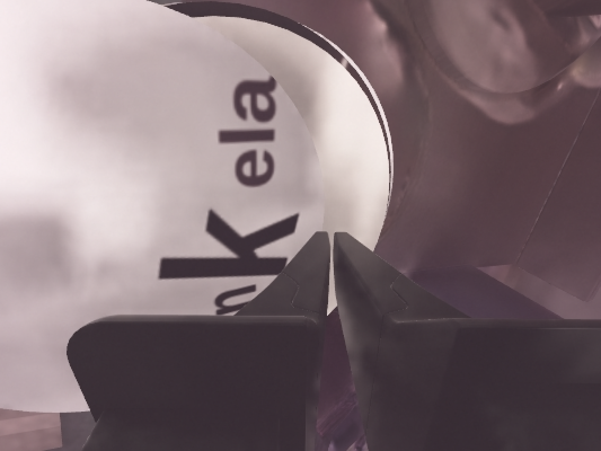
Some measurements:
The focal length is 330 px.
How far apart, point to point, are the point at (341, 315) and the dark-rimmed lid at pixel (208, 6)? -> 9.5 centimetres
What's the distance to the dark-rimmed lid at pixel (208, 6) from the camera position? -> 9.3 centimetres
camera to the point at (220, 62) longer than camera to the point at (369, 436)? (Y/N) -> Y
the depth at the point at (155, 289)? -> 11.5 centimetres
Which is further into the scene, the point at (306, 95) or the point at (73, 204)? -> the point at (306, 95)
is the point at (341, 315) further away than 6.7 centimetres from cam
(Y/N) -> Y
